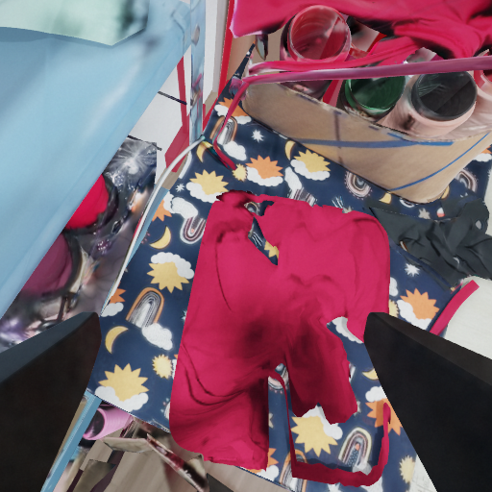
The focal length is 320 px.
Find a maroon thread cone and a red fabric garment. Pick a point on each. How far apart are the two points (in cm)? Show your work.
Maroon thread cone: pixel (310, 33), depth: about 27.7 cm
Red fabric garment: pixel (214, 377), depth: about 28.8 cm
Offset across the image: about 31.0 cm
Depth offset = 28.8 - 27.7 = 1.1 cm
Total distance = sqrt(offset across the image^2 + depth offset^2) = sqrt(31.0^2 + 1.1^2) = 31.0 cm
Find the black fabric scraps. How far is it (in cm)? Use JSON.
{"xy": [438, 245], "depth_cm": 34.1}
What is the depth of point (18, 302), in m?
0.377
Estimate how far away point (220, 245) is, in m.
0.328
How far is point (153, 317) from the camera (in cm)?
30.9
